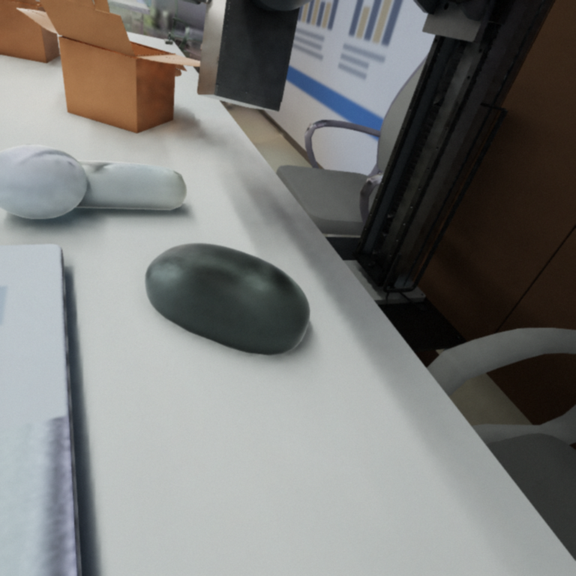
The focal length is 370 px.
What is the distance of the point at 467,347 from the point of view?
0.470m

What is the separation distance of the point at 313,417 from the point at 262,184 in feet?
0.971

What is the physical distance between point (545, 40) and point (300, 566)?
1.558 m

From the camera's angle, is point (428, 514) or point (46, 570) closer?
point (46, 570)

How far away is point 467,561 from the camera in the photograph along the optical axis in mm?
147

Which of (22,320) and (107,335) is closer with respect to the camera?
(22,320)

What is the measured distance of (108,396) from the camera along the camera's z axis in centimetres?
17.0

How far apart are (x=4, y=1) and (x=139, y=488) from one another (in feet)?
2.604

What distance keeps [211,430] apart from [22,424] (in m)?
0.072

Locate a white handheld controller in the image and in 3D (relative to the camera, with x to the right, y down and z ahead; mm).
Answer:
[40, 175], at (-158, -72, 237)

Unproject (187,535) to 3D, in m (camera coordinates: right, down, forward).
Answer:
(-0.036, 0.089, 0.134)

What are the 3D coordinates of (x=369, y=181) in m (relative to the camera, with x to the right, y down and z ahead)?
(0.240, -0.315, 1.094)

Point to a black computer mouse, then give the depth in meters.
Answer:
(206, 274), 0.203 meters

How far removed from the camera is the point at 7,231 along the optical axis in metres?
0.251

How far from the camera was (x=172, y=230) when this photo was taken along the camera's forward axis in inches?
11.68

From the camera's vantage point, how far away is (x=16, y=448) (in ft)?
0.422

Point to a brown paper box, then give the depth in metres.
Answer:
[119,75], 0.426 metres

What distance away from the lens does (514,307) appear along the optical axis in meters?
1.280

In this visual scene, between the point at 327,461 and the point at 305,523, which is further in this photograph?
the point at 327,461

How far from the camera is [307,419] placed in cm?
18.3
